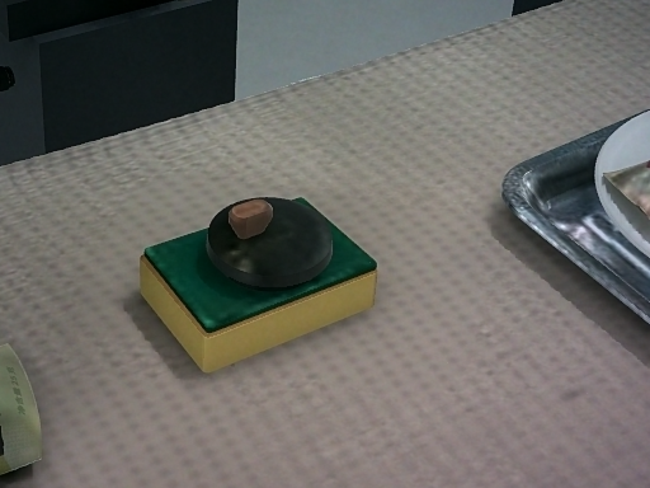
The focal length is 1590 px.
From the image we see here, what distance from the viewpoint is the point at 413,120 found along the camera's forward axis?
3.057ft

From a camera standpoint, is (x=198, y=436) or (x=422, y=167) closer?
(x=198, y=436)

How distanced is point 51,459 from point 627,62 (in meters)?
0.473

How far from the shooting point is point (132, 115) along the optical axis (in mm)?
1046

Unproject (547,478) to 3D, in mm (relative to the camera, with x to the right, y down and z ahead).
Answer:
(101, 106, 718)

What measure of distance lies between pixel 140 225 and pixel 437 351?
0.577ft

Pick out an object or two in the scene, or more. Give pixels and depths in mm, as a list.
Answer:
- black lid (297,248): 761 mm

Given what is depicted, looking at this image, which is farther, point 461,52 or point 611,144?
point 461,52

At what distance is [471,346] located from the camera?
0.783 meters

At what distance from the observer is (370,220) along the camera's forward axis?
855 mm

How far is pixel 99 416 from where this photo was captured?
730 millimetres

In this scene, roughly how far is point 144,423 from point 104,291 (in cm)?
9.5

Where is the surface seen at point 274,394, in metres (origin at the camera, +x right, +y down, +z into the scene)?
(-0.024, 0.071, 0.748)

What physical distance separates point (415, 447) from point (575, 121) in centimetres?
29.1

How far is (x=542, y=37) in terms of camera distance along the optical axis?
39.87 inches

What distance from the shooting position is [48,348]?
2.502 feet

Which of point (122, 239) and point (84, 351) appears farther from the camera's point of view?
point (122, 239)

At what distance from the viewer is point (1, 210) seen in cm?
84.2
